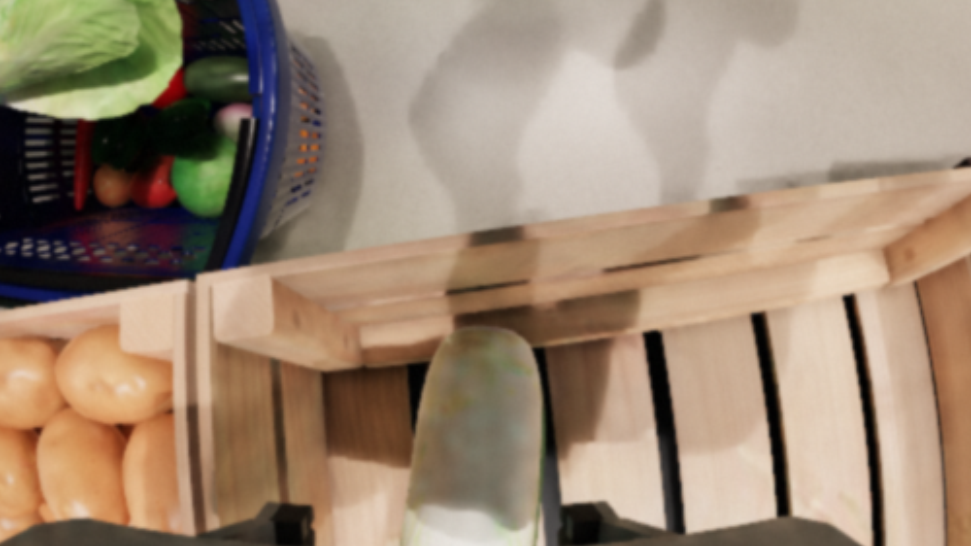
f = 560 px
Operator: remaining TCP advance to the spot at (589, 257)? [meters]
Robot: I'd say 0.080 m.
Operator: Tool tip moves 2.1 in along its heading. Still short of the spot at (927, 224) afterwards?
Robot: yep
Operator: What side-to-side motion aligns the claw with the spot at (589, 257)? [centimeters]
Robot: About 7.0 cm right, I think.
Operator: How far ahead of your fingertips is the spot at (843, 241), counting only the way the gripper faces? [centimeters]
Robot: Looks like 10.1 cm.
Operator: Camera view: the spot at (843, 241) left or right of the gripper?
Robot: right
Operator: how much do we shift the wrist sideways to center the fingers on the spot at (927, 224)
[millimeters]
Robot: 295 mm right, more or less.
